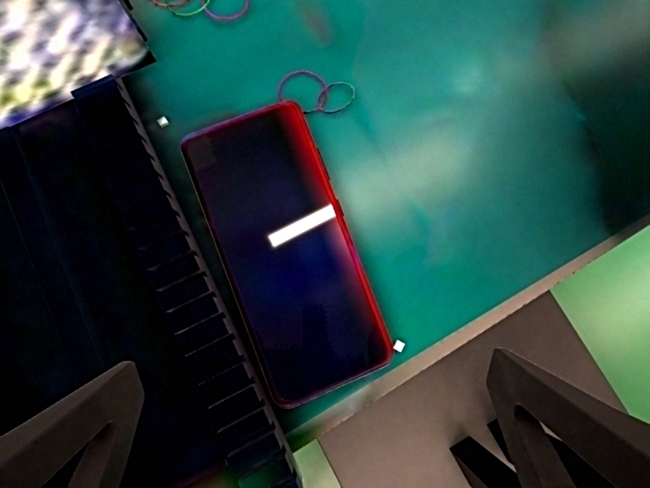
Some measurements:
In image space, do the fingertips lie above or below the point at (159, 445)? Above.
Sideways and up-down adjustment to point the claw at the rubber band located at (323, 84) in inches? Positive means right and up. (0.3, 2.4)
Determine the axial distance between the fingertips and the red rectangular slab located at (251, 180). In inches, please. 5.5
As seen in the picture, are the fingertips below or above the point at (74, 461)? Above.
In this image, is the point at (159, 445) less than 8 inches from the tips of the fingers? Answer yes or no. Yes.
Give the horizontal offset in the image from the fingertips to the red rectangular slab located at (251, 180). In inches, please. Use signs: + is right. -1.4
